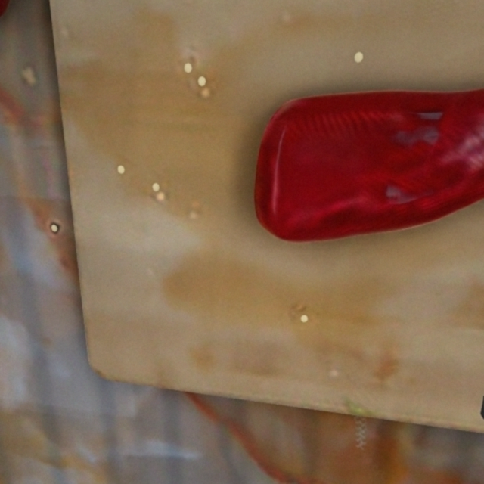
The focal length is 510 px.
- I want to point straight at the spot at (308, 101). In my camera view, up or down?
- up
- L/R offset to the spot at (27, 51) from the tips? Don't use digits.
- left three inches
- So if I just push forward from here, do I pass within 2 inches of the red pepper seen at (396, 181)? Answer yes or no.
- no
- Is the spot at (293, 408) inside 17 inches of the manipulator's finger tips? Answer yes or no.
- yes
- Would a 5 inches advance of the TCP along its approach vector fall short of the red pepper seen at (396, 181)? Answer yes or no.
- no
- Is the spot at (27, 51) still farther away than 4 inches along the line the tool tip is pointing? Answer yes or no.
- yes
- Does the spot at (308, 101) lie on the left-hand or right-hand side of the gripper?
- right
